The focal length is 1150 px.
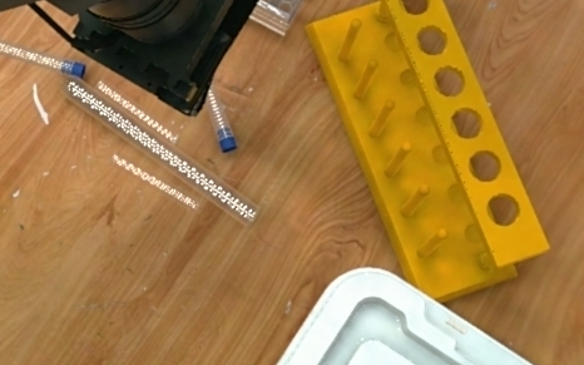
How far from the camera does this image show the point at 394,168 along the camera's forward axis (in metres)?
0.842

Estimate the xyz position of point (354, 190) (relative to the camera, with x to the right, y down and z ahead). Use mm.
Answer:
(46, 6, 876)

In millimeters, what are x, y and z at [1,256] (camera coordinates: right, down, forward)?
(-214, 55, 838)

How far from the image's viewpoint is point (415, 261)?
2.794 feet

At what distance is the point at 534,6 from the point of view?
3.041ft

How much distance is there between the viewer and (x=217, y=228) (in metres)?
0.858

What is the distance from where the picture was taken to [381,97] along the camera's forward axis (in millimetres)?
881

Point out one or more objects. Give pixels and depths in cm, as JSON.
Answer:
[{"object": "large clear test tube", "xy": [176, 156], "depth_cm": 85.0}, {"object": "yellow test tube rack", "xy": [364, 84], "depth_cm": 84.6}, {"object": "small clear test tube", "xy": [122, 166], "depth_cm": 85.1}, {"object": "clear uncapped test tube", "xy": [135, 111], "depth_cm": 86.2}]

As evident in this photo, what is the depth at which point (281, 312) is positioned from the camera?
848 millimetres

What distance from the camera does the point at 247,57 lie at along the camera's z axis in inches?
35.21

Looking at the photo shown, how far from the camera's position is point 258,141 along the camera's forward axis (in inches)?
34.58
